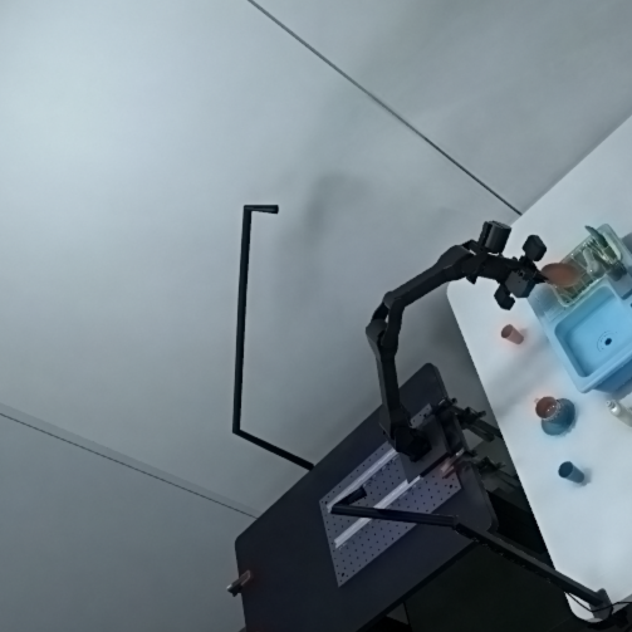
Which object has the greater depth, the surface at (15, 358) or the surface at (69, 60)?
Comparing the surface at (69, 60) and the surface at (15, 358), the more distant object is the surface at (15, 358).

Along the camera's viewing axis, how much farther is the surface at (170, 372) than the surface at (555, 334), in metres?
In this image, the surface at (170, 372) is behind the surface at (555, 334) by roughly 0.65 m.

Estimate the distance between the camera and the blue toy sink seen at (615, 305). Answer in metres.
The image puts the blue toy sink seen at (615, 305) at a depth of 2.29 m.

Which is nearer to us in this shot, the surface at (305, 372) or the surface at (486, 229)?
When the surface at (305, 372) and the surface at (486, 229) are compared by distance to the camera, the closer is the surface at (486, 229).

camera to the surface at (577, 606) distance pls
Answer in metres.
The surface at (577, 606) has a depth from the camera of 2.01 m.

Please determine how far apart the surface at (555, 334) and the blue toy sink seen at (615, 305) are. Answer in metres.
Straight-line distance, the surface at (555, 334) to the blue toy sink seen at (615, 305): 0.15 m.

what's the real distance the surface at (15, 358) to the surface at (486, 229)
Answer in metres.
From the surface at (15, 358) to the surface at (486, 229) it is 1.48 m.

